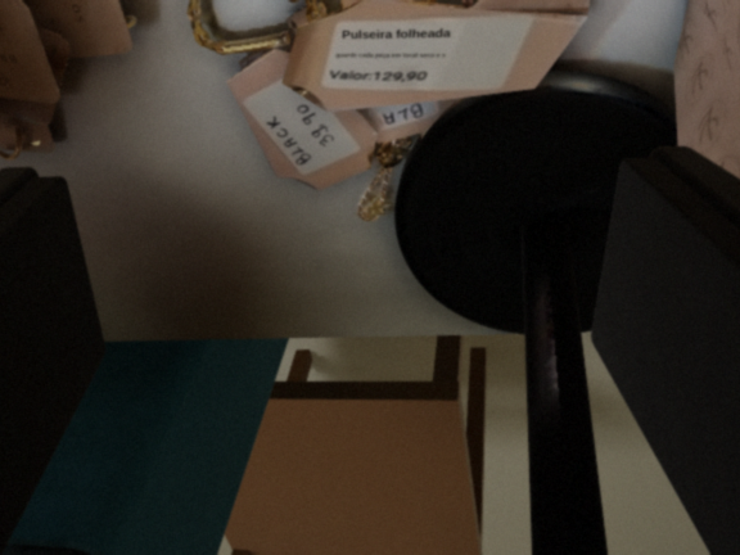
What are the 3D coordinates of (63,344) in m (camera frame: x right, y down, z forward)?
(-0.031, 0.007, 0.068)

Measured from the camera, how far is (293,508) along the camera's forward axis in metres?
1.016

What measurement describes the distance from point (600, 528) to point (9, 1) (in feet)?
0.761

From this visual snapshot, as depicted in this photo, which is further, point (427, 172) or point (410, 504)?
point (410, 504)

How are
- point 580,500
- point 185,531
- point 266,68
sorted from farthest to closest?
point 185,531
point 266,68
point 580,500

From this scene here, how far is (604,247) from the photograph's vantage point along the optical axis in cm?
27.2

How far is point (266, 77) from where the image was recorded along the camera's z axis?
0.250 m

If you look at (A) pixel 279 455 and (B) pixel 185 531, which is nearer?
(B) pixel 185 531

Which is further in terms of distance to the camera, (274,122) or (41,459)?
(274,122)

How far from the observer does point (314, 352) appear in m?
1.472

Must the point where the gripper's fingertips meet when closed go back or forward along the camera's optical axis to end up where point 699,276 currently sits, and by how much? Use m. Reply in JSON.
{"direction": "back", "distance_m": 0.020}

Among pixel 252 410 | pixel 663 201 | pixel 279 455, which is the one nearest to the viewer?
pixel 663 201

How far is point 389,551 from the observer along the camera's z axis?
105.1 centimetres

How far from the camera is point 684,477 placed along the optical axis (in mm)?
60

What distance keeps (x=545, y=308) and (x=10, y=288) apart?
18.8 cm

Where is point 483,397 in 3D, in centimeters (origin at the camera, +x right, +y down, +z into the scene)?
(20.8, 22.1, 128.9)

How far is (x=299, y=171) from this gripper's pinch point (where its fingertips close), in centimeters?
20.9

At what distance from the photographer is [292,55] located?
0.228m

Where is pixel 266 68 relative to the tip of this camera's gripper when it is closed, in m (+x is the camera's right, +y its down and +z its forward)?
(-0.034, -0.073, 0.171)

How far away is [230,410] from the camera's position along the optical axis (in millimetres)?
515

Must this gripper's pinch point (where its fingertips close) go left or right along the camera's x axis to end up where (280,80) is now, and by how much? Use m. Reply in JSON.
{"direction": "left", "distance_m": 0.030}

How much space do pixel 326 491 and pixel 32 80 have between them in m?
0.826

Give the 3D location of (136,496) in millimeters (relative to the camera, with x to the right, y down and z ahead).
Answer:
(-133, 124, 387)

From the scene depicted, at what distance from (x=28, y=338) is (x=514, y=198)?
22.4cm

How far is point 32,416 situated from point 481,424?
1227 mm

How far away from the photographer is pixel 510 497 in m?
1.692
